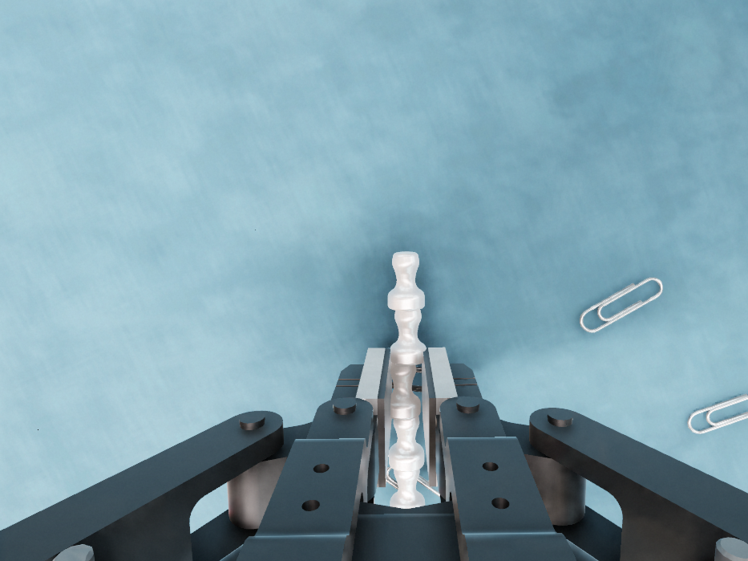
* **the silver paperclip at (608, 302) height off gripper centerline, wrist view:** up 2.1 cm
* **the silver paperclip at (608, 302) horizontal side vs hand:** right
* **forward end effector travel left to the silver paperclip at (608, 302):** 1.8 cm
